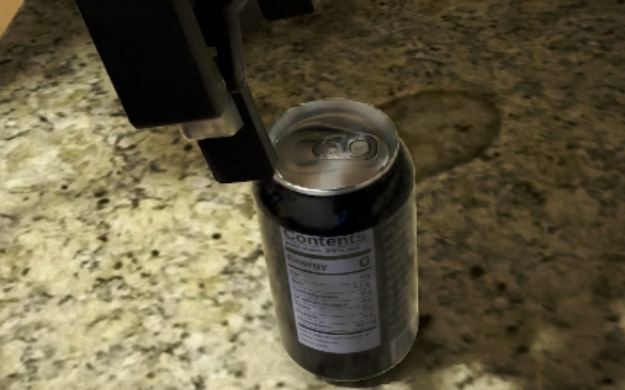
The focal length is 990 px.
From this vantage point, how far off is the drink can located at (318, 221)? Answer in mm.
I'd say 372 mm.

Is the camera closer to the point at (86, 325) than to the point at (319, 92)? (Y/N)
Y

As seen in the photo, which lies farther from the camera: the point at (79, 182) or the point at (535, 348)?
It would be the point at (79, 182).

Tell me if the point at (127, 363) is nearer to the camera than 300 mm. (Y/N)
N

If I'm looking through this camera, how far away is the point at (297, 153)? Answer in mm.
389 mm or so.

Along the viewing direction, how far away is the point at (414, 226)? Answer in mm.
406 mm or so.

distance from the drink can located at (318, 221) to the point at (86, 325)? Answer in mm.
Roughly 172 mm.

